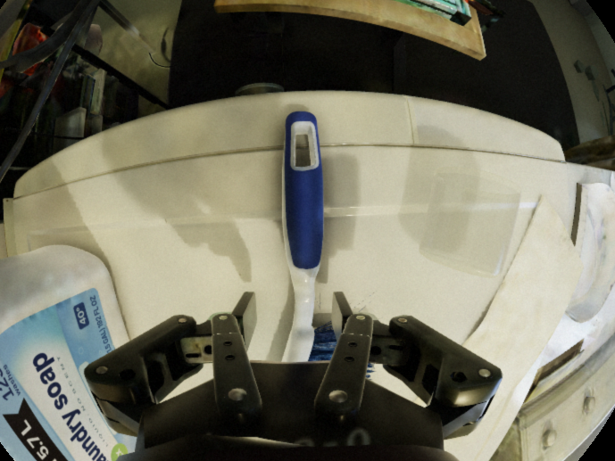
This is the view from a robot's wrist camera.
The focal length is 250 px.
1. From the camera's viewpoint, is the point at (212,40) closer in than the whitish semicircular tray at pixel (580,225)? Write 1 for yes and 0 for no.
0
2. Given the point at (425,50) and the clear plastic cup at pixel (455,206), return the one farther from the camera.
point at (425,50)
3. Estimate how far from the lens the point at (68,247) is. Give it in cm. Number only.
16
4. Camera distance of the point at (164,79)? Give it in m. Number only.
1.09
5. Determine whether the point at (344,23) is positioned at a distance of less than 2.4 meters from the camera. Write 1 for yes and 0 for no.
1
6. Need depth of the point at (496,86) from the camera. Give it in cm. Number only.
112
